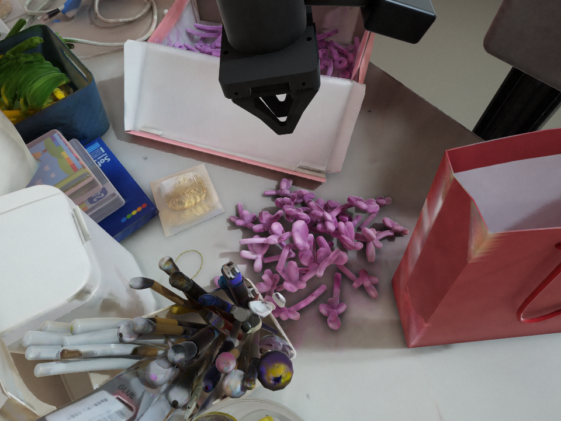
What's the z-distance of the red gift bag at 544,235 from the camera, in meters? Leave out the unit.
0.225
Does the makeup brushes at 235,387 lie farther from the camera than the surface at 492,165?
no
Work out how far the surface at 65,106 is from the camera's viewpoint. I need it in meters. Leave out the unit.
0.473
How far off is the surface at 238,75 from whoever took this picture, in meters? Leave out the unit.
0.239
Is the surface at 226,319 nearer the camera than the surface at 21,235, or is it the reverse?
surface at 21,235
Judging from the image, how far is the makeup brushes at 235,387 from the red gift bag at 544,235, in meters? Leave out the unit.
0.214
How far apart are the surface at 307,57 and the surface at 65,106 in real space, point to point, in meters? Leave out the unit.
0.385
